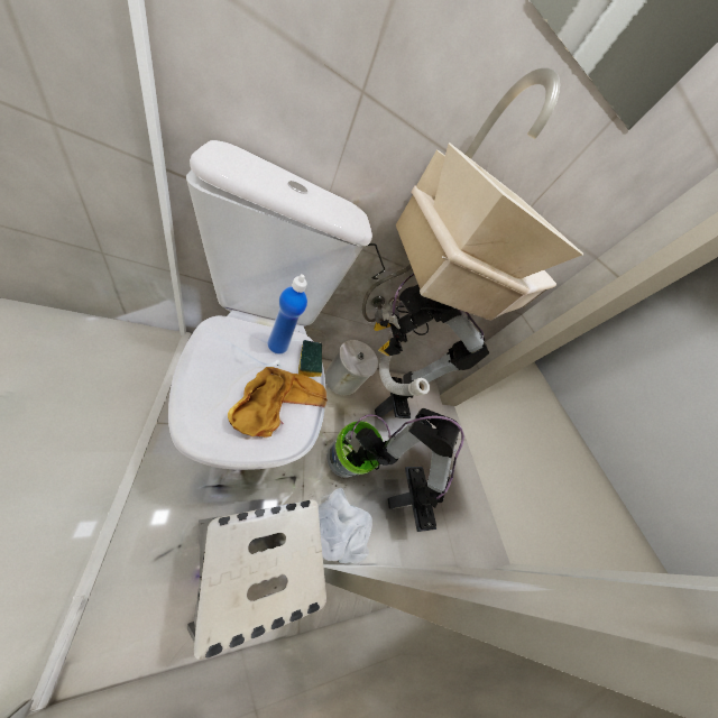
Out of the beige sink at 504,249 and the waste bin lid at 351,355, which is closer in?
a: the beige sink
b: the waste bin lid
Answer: a
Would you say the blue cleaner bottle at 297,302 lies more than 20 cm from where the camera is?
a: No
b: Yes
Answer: b
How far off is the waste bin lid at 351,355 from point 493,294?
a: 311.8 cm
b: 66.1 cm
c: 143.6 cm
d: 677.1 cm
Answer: b
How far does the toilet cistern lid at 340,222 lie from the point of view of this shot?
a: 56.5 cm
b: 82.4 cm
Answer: a
